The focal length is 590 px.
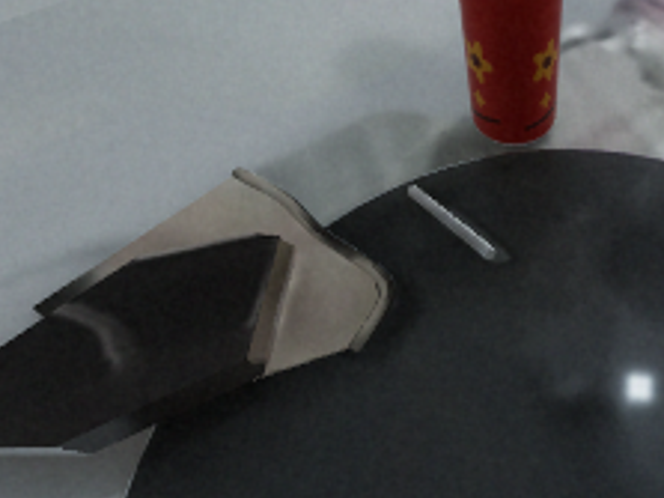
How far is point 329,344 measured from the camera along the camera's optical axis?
299mm

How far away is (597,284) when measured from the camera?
0.269 metres

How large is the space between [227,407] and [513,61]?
22.3 cm

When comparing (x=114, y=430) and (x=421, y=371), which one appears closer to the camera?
(x=421, y=371)

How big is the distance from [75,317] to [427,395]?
0.562ft

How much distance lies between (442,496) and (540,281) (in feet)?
0.348

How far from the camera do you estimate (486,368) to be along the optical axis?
261 millimetres

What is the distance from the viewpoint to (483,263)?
11.73 inches

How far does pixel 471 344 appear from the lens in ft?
0.887

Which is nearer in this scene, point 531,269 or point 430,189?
point 531,269

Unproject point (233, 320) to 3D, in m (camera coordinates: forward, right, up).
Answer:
(0.301, -0.039, -0.031)

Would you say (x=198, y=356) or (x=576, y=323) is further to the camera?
(x=198, y=356)

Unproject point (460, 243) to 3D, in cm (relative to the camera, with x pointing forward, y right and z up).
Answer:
(31.4, 6.4, 0.3)

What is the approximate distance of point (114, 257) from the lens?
0.391 meters

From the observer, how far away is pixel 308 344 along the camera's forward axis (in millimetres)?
304

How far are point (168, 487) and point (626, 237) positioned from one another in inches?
9.39

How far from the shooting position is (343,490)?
25.9 centimetres
